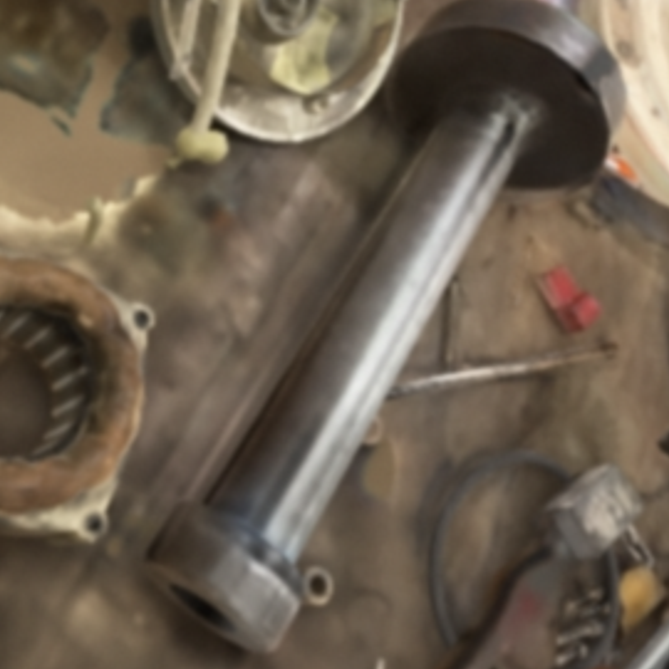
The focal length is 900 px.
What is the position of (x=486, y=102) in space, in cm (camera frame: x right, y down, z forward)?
(6.2, -9.9, 38.6)

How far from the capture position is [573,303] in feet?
1.478

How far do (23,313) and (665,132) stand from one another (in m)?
0.347

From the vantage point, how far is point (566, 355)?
44.5 cm

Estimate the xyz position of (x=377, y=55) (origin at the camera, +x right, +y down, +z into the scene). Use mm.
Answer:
(18, -119, 377)

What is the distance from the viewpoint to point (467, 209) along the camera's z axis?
36.2 cm

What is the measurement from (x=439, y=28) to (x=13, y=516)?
0.258 m

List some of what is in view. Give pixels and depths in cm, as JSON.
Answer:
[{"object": "flanged steel cylinder", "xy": [553, 85], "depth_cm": 37.3}]

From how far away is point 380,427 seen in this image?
37.3 cm

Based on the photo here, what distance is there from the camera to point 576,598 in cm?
41.3

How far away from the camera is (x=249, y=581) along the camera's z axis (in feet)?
0.899

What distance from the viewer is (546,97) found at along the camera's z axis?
37.9 centimetres

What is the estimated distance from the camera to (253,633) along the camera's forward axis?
27.9cm
